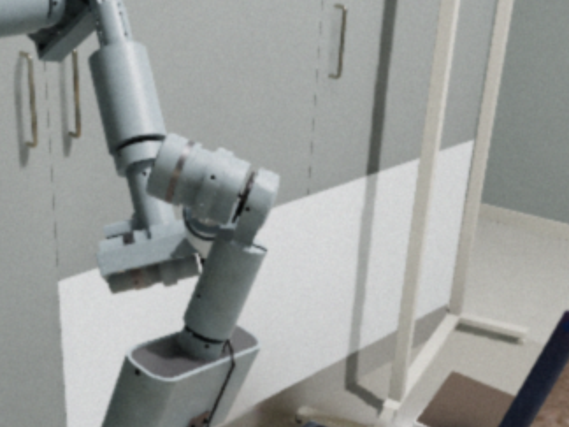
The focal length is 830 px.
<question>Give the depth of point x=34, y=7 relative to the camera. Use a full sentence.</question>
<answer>Measured from the camera, point x=34, y=7 is 99.0 centimeters away.</answer>
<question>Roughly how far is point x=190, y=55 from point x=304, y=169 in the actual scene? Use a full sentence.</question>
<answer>The 3D distance between point x=190, y=55 and point x=304, y=169 comes to 53.2 centimeters.</answer>
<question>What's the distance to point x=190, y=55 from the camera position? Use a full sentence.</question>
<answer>Looking through the camera, point x=190, y=55 is about 181.5 centimeters away.</answer>
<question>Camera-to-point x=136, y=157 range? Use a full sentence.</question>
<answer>Point x=136, y=157 sits 96.7 centimeters from the camera.</answer>
